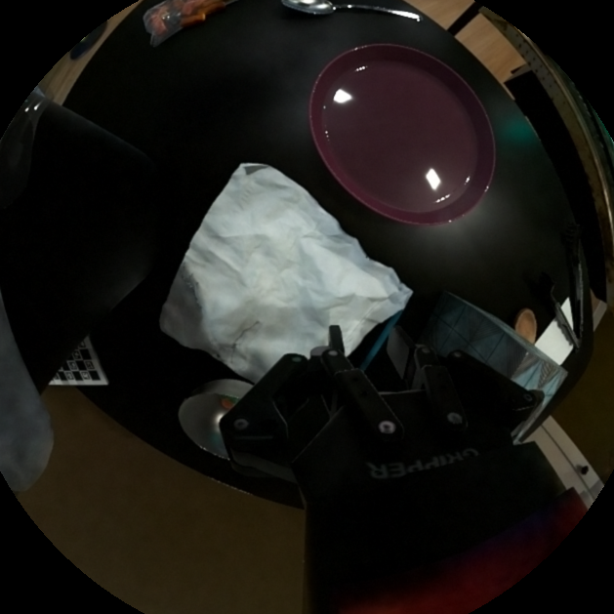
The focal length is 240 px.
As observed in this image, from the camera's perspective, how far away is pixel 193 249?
0.212m

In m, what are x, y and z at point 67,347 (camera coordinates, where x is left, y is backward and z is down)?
(0.144, -0.092, 0.025)

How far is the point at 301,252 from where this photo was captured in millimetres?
213

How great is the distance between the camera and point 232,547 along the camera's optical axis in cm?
27.5

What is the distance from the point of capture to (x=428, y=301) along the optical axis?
0.236 meters

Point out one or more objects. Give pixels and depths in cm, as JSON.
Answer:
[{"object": "purple plate", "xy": [366, 136], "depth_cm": 17.1}, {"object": "blue pencil", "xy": [369, 356], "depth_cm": 25.4}, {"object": "crumpled cloth", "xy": [236, 307], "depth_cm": 22.7}]

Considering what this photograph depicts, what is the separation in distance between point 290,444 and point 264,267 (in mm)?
172

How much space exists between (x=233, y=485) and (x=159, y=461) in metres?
0.161

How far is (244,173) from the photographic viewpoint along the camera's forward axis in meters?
0.185

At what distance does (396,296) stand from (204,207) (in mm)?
202

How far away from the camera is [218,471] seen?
0.367 m

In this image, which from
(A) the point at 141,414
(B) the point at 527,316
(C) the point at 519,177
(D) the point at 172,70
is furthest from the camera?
(A) the point at 141,414

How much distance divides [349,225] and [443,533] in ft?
0.713

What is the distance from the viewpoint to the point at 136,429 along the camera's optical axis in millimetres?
330

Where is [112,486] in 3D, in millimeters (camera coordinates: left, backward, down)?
(330, -228, 306)

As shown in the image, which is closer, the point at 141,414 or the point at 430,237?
the point at 430,237

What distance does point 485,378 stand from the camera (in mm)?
91

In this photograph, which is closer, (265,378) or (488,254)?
(265,378)
